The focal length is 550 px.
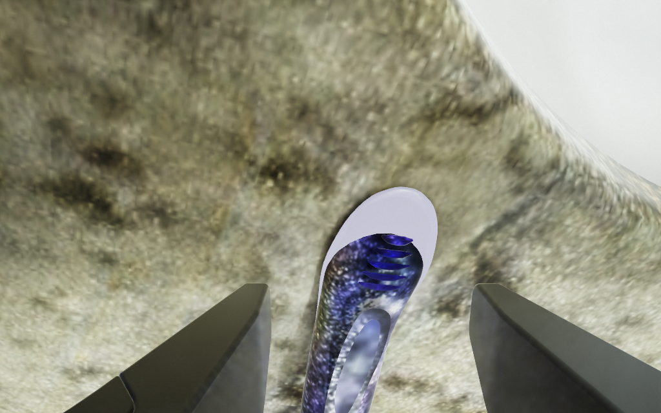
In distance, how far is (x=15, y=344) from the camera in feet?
0.380

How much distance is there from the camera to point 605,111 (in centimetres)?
13.5

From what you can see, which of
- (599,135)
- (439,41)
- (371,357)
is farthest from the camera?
(599,135)

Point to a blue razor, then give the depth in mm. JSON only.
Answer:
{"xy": [361, 296], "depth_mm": 97}

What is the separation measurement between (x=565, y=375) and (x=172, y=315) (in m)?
0.077

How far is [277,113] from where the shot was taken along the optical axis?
0.079m

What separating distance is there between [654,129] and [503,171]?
0.262 feet

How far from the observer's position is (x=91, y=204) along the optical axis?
3.52 inches

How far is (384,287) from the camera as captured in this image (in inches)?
3.70

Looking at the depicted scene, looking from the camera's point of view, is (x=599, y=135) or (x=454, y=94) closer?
(x=454, y=94)

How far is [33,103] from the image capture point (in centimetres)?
7.6

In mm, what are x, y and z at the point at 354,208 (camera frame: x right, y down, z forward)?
(4, 0, 92)

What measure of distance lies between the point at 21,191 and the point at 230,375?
0.049 meters

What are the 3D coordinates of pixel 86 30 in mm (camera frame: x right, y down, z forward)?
(-31, -22, 69)

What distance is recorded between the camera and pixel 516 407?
2.92 inches

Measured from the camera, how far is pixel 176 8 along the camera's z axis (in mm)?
68

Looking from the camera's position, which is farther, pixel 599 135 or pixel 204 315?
pixel 599 135
